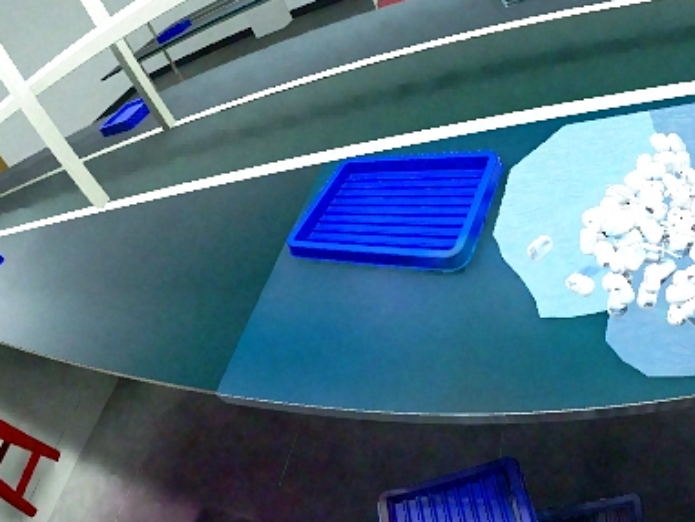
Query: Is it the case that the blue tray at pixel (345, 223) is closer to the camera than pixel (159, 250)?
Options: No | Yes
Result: Yes
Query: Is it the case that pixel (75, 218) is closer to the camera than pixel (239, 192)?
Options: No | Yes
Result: No
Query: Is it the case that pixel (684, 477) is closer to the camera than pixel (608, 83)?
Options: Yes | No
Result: No
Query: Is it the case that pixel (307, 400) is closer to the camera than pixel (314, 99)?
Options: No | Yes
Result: Yes
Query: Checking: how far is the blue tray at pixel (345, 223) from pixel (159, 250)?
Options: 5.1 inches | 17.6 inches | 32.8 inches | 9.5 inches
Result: 17.6 inches
